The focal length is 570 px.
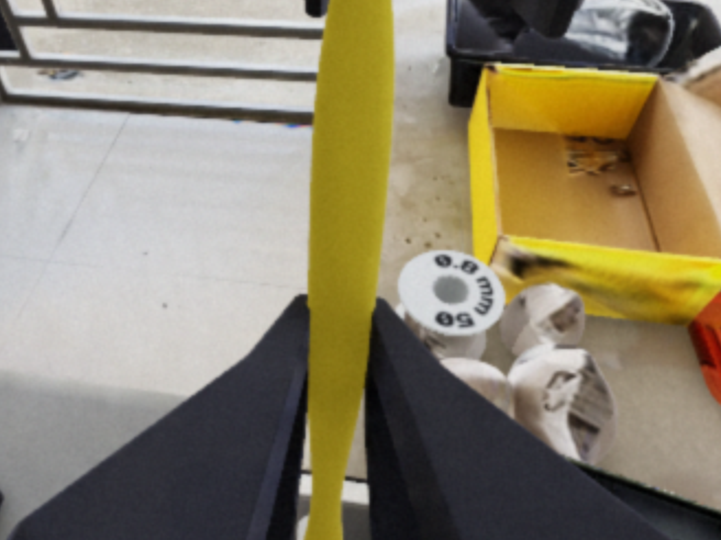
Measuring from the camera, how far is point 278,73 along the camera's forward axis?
4.085 feet

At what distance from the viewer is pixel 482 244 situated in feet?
1.190

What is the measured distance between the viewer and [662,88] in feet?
1.386

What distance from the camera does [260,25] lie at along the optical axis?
1.159 meters

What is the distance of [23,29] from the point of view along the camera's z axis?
117.5 cm

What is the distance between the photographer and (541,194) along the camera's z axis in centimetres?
42.6

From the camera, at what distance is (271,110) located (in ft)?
4.345

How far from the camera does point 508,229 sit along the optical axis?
0.401m

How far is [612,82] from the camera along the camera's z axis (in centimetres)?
43.6

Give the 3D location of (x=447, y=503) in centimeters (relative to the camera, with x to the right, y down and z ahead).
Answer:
(0.7, 2.0, 5.3)
